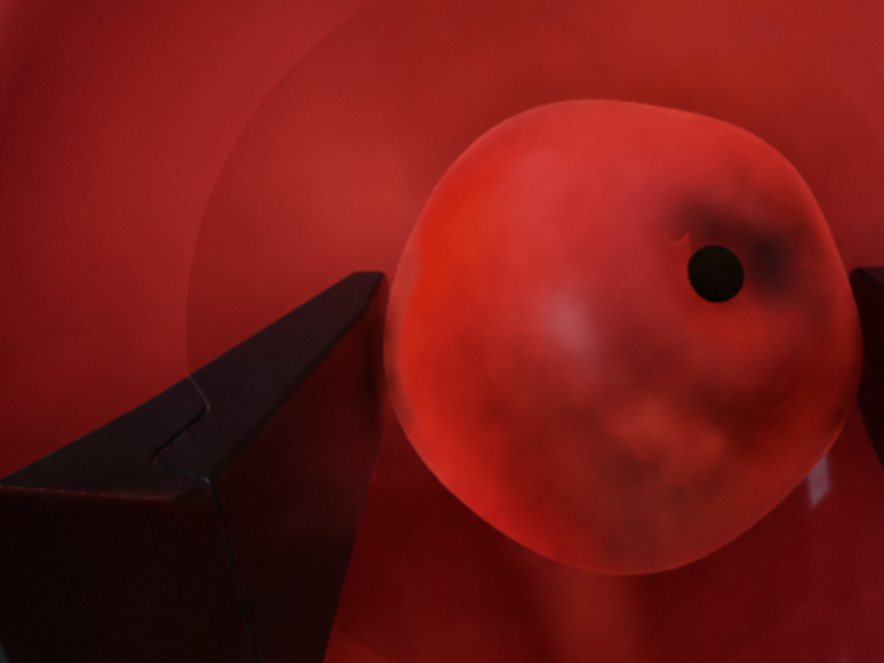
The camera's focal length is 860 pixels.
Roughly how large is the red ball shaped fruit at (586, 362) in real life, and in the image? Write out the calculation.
Real span ~ 5.2 cm
Edge pixels: (454, 495), (788, 160)
Span in pixels = sqrt((788 - 454)**2 + (495 - 160)**2) = 473 px
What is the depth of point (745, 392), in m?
0.084
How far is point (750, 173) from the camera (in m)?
0.091
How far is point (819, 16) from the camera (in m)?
0.125
